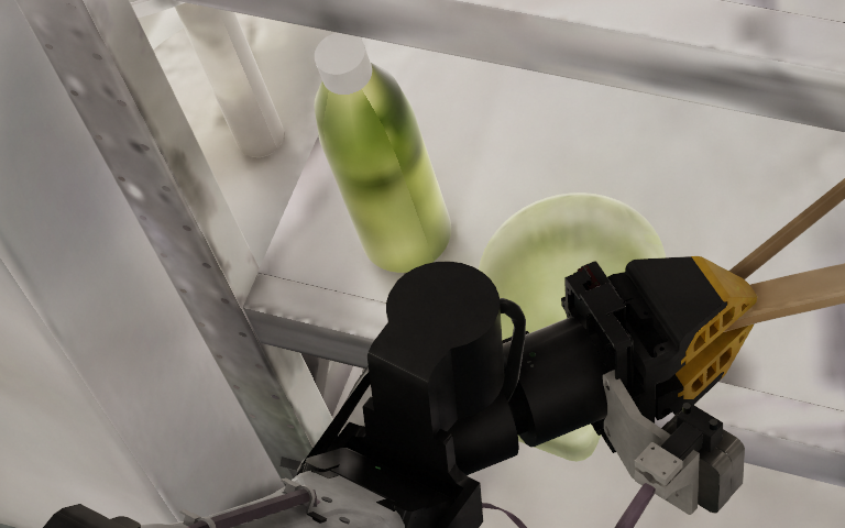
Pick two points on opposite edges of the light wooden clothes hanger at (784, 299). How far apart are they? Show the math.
True size ~ 2.2 cm
Edge pixels: (779, 277), (788, 315)
Size in pixels = sqrt((788 - 779)**2 + (315 - 277)**2) = 39 px
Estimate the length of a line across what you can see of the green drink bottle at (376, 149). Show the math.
True size ~ 6.3 cm
Edge pixels: (331, 168), (421, 132)
Size in pixels = sqrt((421 - 331)**2 + (168 - 132)**2) = 97 px
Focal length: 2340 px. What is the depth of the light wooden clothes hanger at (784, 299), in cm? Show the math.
Depth = focal length * true size / size in pixels = 2340 * 2.2 / 39 = 132.0 cm
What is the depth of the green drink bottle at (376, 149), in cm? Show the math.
Depth = focal length * true size / size in pixels = 2340 * 6.3 / 97 = 152.0 cm
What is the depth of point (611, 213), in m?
1.52
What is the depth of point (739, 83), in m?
1.16
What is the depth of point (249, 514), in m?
1.05
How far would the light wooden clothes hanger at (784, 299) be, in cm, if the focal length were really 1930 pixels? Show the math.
Depth = focal length * true size / size in pixels = 1930 * 2.2 / 39 = 108.9 cm
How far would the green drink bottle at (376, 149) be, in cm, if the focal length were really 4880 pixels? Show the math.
Depth = focal length * true size / size in pixels = 4880 * 6.3 / 97 = 316.9 cm
